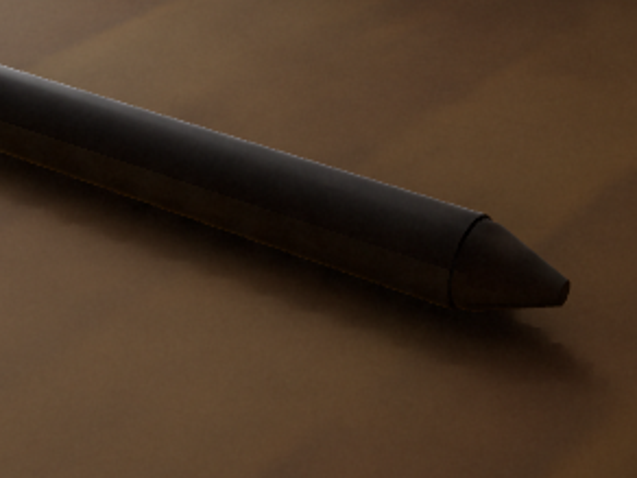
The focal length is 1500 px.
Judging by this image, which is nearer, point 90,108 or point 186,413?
point 186,413

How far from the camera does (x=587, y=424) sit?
166mm

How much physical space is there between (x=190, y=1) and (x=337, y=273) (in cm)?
9.7

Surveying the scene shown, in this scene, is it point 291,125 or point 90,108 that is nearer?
point 90,108

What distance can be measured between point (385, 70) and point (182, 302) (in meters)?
0.076

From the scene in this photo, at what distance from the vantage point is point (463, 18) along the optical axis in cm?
26.7

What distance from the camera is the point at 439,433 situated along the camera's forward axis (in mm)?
164

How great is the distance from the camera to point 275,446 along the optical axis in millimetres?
161

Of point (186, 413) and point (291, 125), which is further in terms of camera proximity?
point (291, 125)

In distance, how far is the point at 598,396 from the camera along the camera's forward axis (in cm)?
17.1

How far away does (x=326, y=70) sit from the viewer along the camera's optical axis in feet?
0.808

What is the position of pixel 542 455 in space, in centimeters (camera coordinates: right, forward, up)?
(2.3, 16.2, -2.3)

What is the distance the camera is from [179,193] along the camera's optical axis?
19.5 cm

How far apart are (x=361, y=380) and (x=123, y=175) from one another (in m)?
0.048

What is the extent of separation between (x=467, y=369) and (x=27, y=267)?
58 millimetres

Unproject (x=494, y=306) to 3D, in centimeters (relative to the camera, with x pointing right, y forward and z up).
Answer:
(2.0, 17.9, -0.8)

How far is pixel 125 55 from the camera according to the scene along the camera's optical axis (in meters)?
0.250
